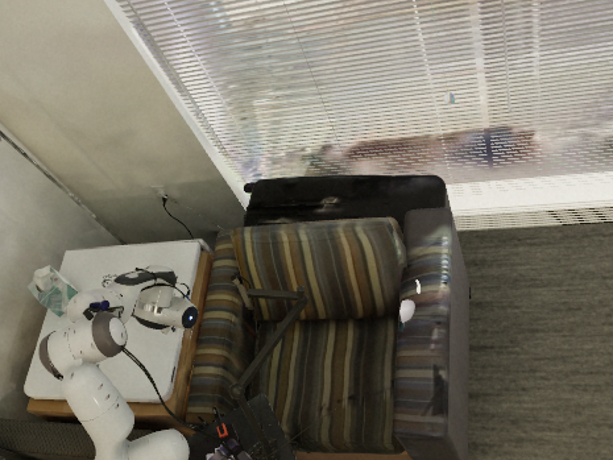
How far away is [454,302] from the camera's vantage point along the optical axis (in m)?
2.30

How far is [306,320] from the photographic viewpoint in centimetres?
250.5

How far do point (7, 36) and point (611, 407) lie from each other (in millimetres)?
2441

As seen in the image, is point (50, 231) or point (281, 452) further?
point (50, 231)

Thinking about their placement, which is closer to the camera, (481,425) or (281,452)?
(281,452)

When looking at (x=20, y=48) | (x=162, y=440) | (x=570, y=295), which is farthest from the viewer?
(x=570, y=295)

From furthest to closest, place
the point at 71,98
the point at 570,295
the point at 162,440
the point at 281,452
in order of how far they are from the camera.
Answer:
1. the point at 570,295
2. the point at 71,98
3. the point at 281,452
4. the point at 162,440

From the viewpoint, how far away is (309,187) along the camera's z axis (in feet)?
9.09

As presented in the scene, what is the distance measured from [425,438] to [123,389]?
1018mm

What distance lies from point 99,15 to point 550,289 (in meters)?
1.94

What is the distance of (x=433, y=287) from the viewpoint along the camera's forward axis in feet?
7.32

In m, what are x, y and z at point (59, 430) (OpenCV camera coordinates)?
(-0.869, 0.707, 2.353)

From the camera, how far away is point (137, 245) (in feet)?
8.67

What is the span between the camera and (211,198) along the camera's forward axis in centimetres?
300.5

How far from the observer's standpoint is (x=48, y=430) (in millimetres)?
2367

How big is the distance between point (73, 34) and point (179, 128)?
20.73 inches

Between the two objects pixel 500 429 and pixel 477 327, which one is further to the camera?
pixel 477 327

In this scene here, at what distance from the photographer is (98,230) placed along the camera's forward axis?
3.27 m

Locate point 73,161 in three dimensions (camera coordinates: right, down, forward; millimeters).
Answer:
(-987, -290, 2875)

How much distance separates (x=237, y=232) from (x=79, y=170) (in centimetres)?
94.0

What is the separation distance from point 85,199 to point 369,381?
1625 millimetres

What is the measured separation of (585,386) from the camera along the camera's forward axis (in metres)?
2.53

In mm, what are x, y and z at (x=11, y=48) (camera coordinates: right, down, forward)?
(-1006, -620, 2320)
